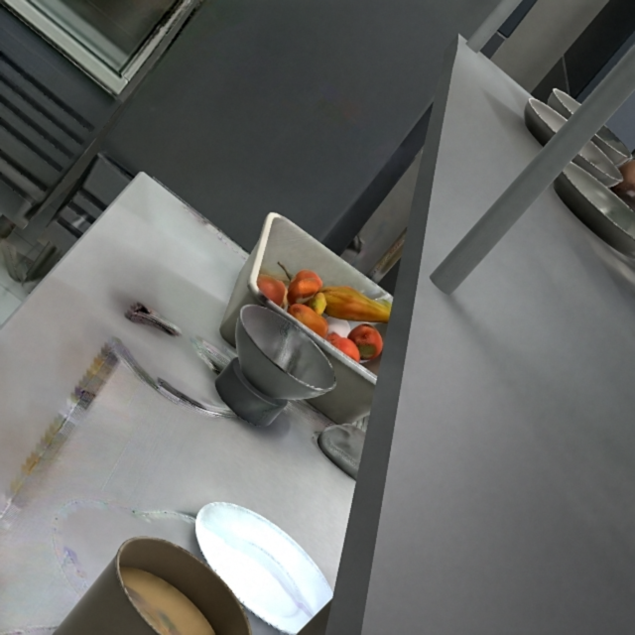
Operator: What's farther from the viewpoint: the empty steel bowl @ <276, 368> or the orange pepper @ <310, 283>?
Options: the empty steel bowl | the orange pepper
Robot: the orange pepper
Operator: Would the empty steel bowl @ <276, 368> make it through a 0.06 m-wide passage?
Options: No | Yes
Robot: No
